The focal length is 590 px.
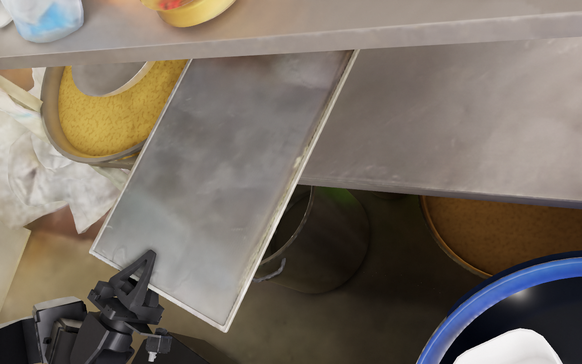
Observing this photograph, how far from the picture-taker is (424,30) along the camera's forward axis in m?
0.542

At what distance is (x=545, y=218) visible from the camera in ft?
4.459

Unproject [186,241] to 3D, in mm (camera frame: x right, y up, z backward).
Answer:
(-155, -87, -863)

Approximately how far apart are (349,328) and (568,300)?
1.084m

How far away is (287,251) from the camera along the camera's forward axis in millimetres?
1514

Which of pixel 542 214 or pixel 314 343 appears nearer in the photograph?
pixel 542 214

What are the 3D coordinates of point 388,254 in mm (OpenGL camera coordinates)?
(307, -227, -1834)

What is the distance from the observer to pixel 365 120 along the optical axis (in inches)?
41.77

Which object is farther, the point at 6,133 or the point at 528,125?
the point at 6,133

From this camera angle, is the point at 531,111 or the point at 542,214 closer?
the point at 531,111

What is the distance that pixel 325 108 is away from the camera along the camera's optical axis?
829 mm

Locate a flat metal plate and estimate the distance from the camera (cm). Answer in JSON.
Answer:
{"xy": [195, 147], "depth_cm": 92.3}

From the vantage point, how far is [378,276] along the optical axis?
1825 millimetres

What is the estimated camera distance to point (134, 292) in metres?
0.851

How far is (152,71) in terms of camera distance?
1.195 metres

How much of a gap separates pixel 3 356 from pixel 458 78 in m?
0.923

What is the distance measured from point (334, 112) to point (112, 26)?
46.1 centimetres

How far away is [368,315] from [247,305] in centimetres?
45.0
